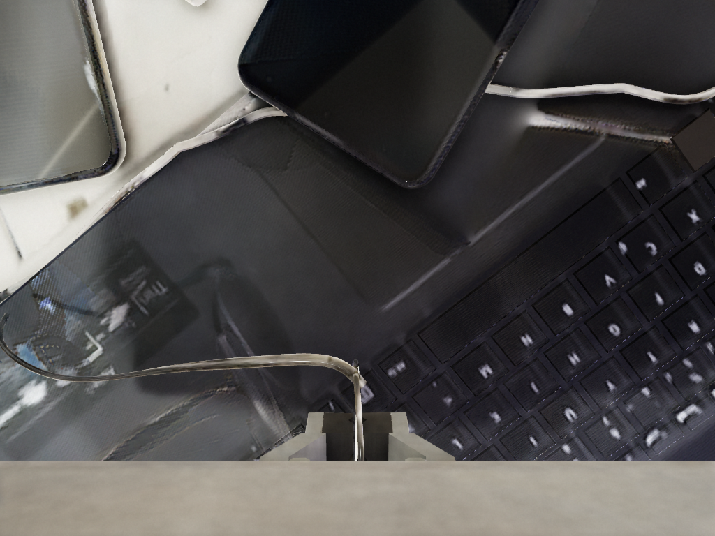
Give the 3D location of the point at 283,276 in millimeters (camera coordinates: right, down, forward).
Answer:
(-27, 3, 233)

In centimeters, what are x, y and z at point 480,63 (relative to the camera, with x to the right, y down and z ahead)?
(3.9, -6.5, 20.1)

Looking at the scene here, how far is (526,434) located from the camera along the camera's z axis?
0.246 m

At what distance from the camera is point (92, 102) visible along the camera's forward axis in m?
0.222

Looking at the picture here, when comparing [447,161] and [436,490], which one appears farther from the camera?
[447,161]

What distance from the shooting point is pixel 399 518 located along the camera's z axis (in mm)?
133

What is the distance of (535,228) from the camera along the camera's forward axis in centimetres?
23.0

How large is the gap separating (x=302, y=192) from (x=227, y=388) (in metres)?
0.080

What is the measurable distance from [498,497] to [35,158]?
0.630ft

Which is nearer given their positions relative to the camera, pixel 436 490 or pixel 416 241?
pixel 436 490

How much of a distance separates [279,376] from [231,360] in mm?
51

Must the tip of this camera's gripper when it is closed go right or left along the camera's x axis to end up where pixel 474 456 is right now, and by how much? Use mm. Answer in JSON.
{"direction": "right", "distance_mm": 46}

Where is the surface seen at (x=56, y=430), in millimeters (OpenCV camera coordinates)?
(-116, 63, 244)

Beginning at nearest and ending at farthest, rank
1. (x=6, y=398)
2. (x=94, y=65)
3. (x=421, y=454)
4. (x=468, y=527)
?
1. (x=468, y=527)
2. (x=421, y=454)
3. (x=94, y=65)
4. (x=6, y=398)

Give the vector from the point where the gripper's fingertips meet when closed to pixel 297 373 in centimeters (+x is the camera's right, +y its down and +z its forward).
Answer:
(-2.3, -1.4, 3.0)

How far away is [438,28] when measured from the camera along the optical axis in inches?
7.95

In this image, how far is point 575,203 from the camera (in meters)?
0.229

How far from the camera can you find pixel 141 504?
0.451ft

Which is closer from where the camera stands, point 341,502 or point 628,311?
point 341,502

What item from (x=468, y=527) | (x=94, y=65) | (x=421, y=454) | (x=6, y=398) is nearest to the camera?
(x=468, y=527)

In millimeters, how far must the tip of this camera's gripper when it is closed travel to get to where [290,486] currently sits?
68

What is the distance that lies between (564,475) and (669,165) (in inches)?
5.16

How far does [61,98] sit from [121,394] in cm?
11.0

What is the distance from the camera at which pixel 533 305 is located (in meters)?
0.236

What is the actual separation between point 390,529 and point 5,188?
186 mm

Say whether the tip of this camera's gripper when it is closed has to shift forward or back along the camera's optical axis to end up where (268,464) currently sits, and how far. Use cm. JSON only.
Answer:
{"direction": "back", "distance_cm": 5.5}

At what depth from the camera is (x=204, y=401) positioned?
242 mm
